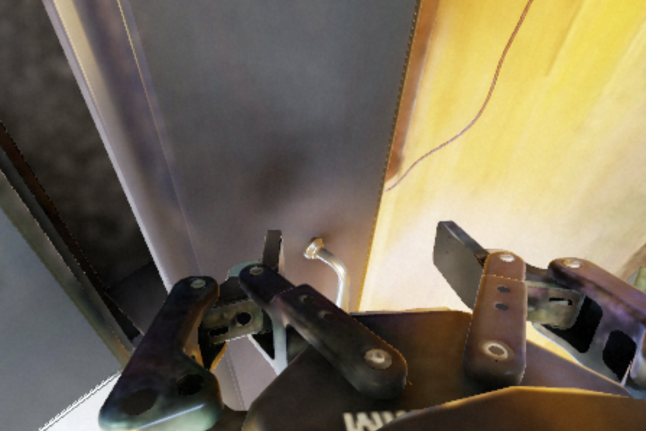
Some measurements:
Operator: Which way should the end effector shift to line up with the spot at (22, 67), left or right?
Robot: Left
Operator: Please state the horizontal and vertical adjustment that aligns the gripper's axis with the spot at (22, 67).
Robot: Left 31.6 cm / up 7.8 cm
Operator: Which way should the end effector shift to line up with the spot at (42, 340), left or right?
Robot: Left
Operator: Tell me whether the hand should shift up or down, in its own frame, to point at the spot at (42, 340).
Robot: Down
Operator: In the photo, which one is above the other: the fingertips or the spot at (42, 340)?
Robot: The fingertips
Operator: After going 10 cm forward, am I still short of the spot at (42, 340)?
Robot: Yes
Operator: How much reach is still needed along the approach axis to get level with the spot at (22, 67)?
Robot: 29.5 cm
